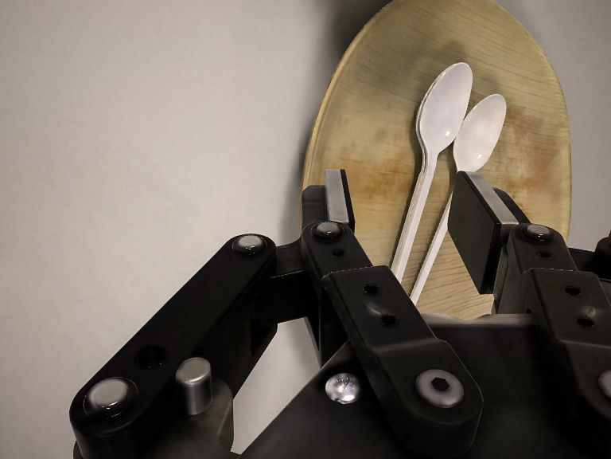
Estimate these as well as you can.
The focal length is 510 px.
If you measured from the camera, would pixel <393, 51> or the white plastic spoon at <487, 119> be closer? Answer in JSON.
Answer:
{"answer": "pixel <393, 51>"}
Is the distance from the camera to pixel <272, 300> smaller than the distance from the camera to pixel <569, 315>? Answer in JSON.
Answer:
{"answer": false}
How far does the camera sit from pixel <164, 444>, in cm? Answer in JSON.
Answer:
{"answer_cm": 7.9}
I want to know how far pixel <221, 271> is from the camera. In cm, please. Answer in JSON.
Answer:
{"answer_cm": 10.7}
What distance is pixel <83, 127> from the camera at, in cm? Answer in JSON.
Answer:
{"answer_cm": 20.0}
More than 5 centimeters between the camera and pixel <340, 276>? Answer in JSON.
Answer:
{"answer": true}
